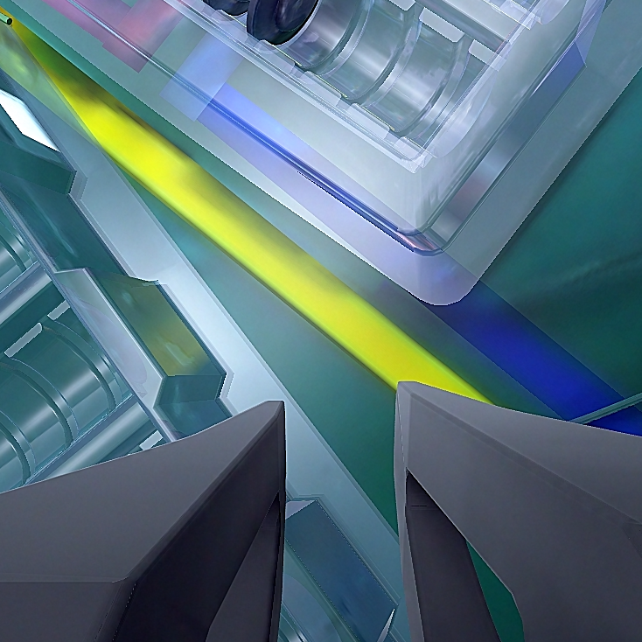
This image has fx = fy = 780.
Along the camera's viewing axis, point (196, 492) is 5.2 centimeters out.
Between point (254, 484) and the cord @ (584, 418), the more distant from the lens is the cord @ (584, 418).
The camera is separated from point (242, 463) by 6.6 centimeters.
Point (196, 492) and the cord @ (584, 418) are 21.7 centimeters apart.
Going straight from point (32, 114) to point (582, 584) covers 29.0 centimeters.
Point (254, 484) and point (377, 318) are 20.1 centimeters apart.
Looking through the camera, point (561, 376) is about 25.8 centimeters away.
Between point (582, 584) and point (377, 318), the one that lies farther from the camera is point (377, 318).
